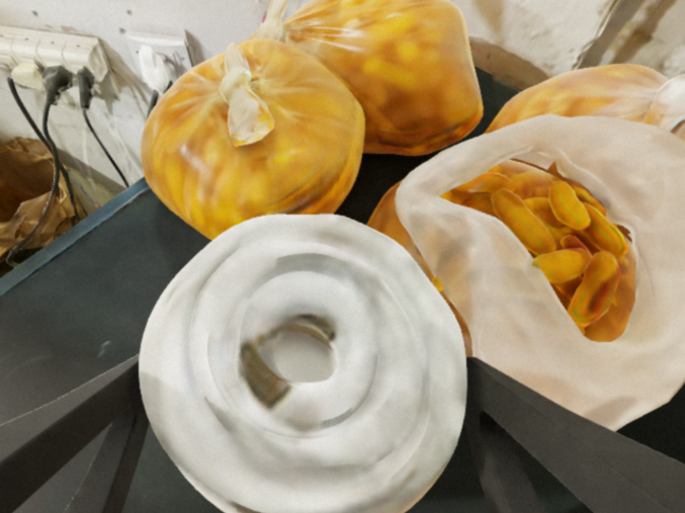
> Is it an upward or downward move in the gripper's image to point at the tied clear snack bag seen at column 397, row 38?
up
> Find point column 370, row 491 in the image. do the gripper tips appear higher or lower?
higher
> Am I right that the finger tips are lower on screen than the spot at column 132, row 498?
no
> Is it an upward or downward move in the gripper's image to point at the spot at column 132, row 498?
down
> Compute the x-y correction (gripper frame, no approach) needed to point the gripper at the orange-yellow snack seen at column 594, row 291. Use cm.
12.9 cm right; 1.1 cm down
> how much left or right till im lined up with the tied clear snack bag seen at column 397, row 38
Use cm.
6.1 cm right
